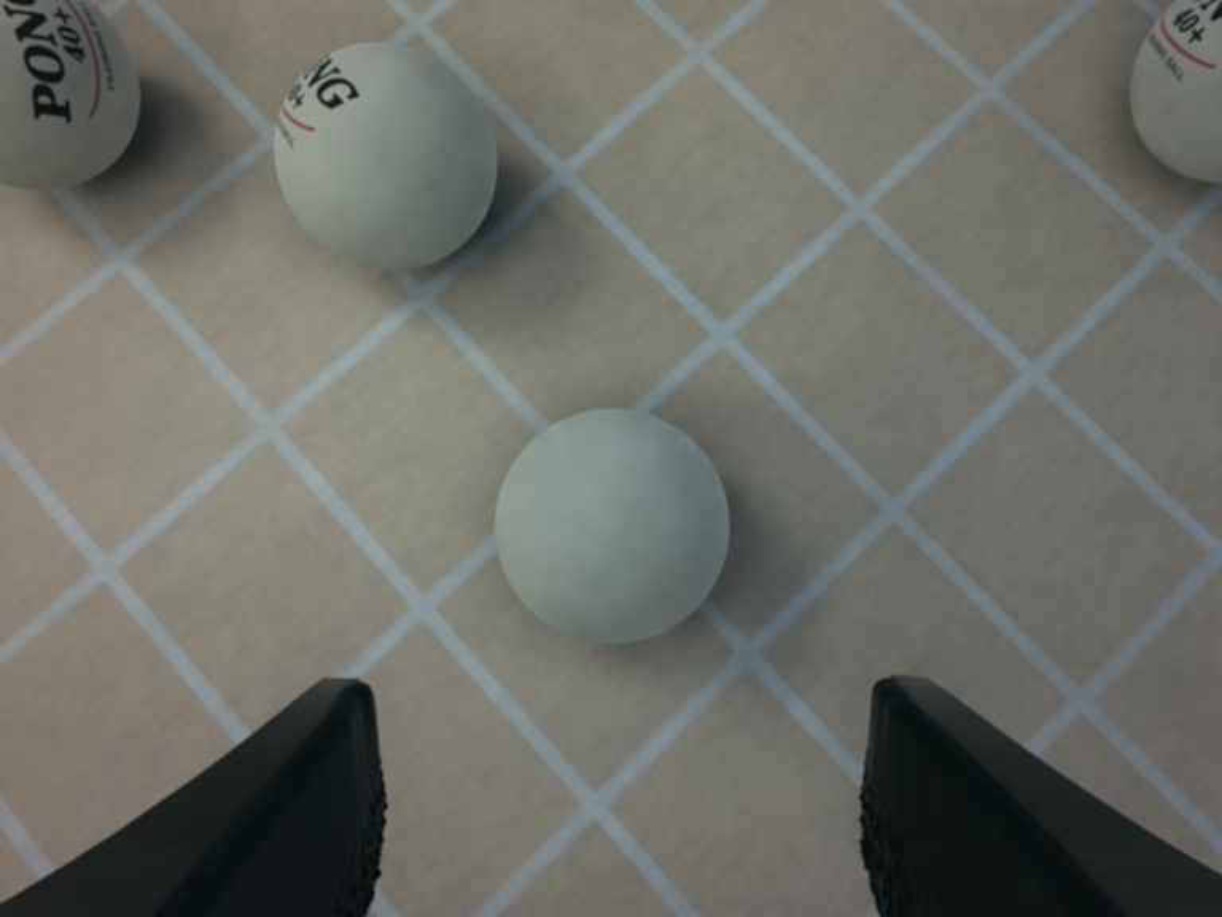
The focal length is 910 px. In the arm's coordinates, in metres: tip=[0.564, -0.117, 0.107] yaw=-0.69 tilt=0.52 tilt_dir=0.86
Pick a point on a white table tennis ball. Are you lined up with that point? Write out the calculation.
White table tennis ball: pixel (403, 191)
Spot straight below the gripper: (616, 707)
Offset right in the image ≈ -0.036 m
Offset up in the image ≈ 0.087 m
Image right, in the arm's axes = (cos(yaw), sin(yaw)) = (cos(-0.69), sin(-0.69)) = (0.771, -0.637)
Image up, in the arm's axes = (-sin(yaw), cos(yaw)) = (0.637, 0.771)
Move = offset right × image right + offset up × image up = -0.036 × (0.771, -0.637) + 0.087 × (0.637, 0.771) = (0.028, 0.090) m
New position = tip + move = (0.564, -0.117) + (0.028, 0.090) = (0.592, -0.027) m
Length of the move = √(0.028² + 0.090²) = 0.094 m
Lined up (within 0.02 m)? 0.094 ≥ 0.02, so no
